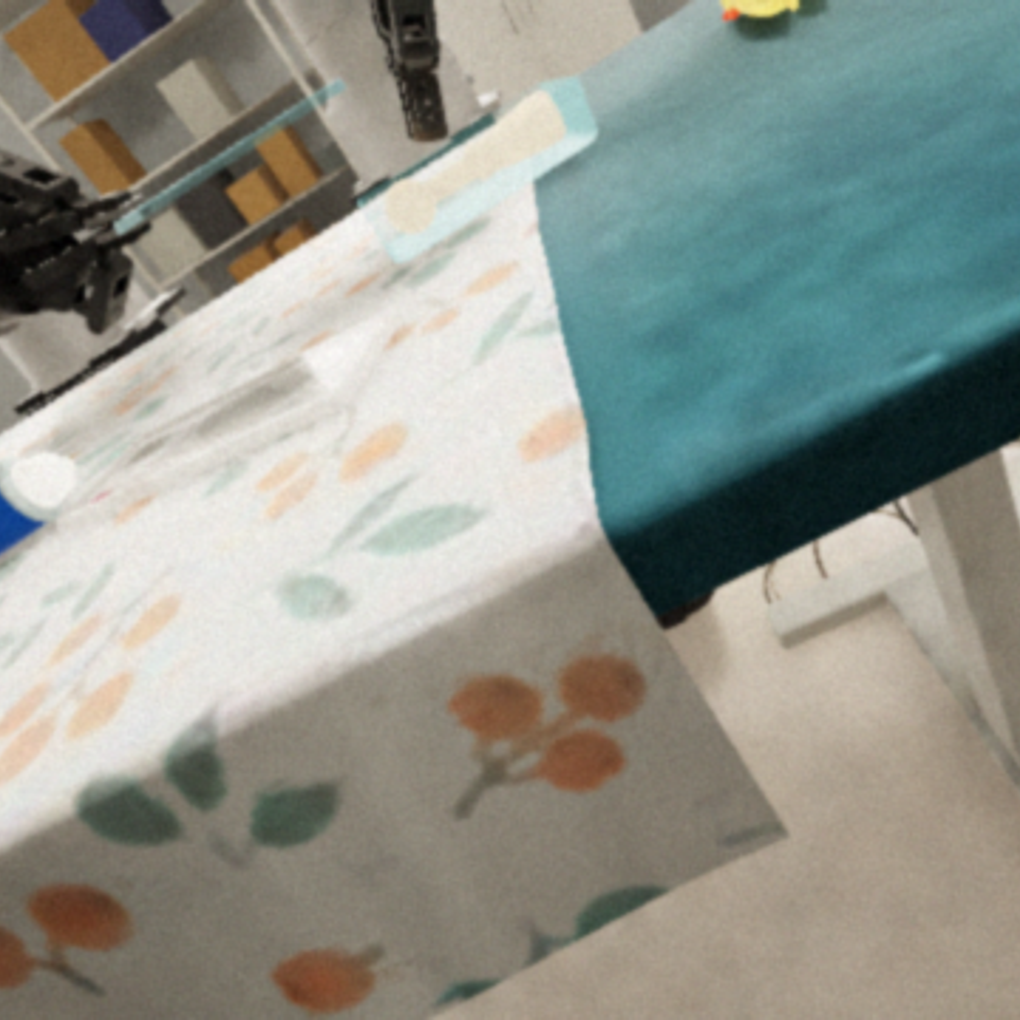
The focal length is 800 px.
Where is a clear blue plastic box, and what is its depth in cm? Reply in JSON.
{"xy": [525, 148], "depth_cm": 44.6}
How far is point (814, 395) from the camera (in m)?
0.162
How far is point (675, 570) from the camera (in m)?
0.167
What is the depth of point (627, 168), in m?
0.381
